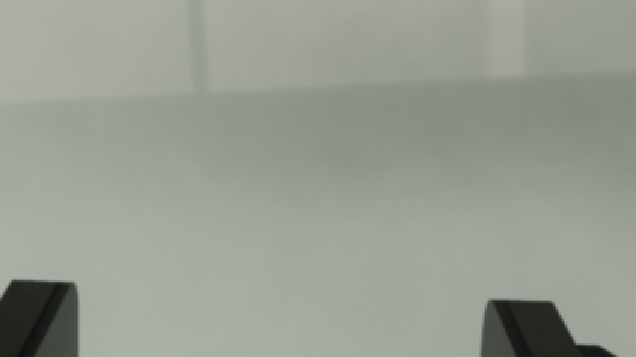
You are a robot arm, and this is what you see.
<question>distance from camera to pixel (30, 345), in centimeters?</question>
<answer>Approximately 13.2 centimeters.</answer>
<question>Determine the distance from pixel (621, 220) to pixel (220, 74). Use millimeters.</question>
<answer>Approximately 68 millimeters.</answer>
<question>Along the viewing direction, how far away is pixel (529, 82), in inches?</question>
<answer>Approximately 8.6 inches.</answer>
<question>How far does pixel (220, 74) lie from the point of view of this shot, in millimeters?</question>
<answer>Approximately 217 millimeters.</answer>
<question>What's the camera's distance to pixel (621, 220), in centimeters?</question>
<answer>Approximately 22.5 centimeters.</answer>
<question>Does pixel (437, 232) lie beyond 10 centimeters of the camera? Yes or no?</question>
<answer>Yes.</answer>
